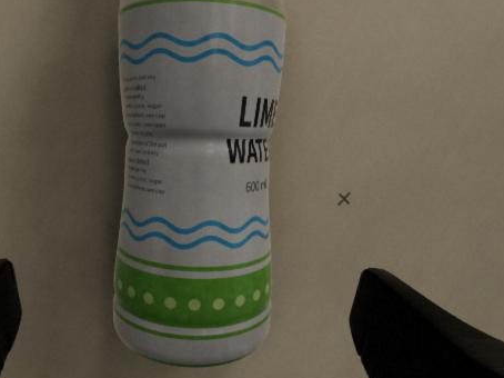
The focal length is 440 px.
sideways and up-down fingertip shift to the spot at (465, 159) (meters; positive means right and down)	(+0.16, -0.01)
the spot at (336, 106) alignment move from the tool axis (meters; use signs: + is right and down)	(+0.08, -0.03)
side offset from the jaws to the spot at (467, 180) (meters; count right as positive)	+0.16
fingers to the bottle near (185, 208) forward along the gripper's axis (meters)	0.04
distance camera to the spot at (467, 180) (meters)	0.22
